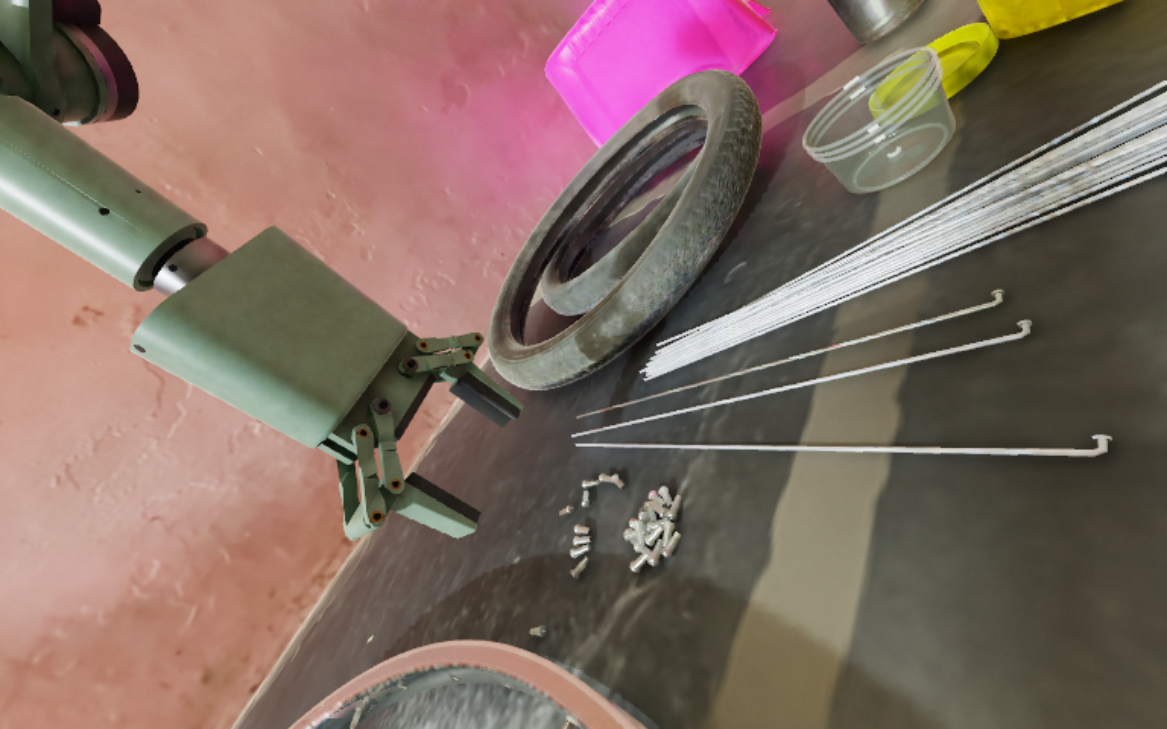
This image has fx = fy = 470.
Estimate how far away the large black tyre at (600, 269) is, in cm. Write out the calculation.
Physical size ≈ 36.5 cm
Endpoints: (507, 381), (750, 89)
Size in pixels = √((750 - 507)² + (381 - 89)²) = 380 px
Distance = focal length · physical size / size in pixels = 470 · 36.5 / 380 = 45.1 cm
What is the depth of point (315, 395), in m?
0.242
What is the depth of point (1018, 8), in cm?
27.6
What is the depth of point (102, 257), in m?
0.220
